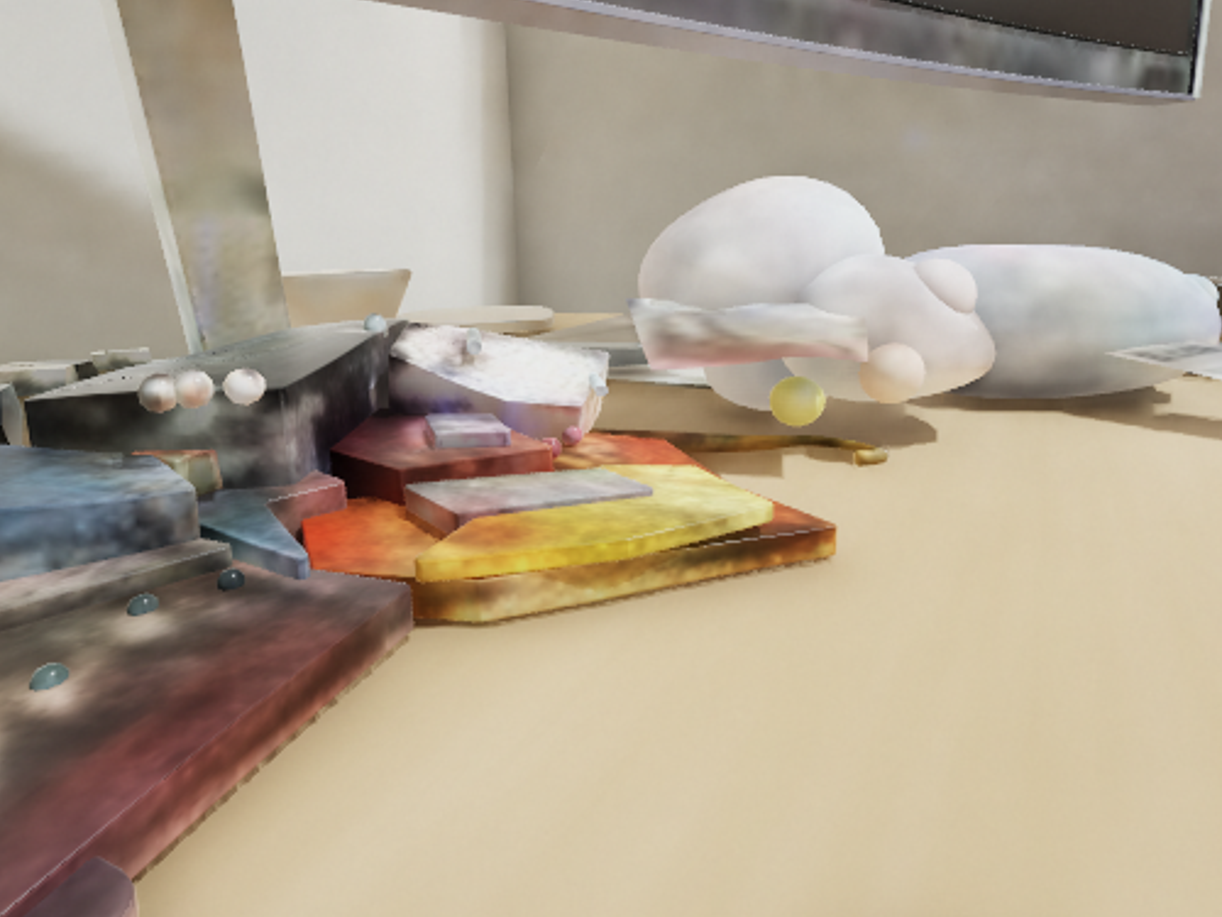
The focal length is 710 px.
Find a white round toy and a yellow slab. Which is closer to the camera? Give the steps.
White round toy: pixel (788, 289), depth ≈ 15.3 cm
Yellow slab: pixel (678, 509), depth ≈ 9.7 cm
Comparison: 9.7 < 15.3
Closer to the camera: yellow slab
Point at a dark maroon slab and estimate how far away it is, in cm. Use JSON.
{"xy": [30, 744], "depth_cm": 5.9}
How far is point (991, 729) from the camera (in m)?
0.07
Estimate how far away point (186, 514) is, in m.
0.09
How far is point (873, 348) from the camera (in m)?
0.14
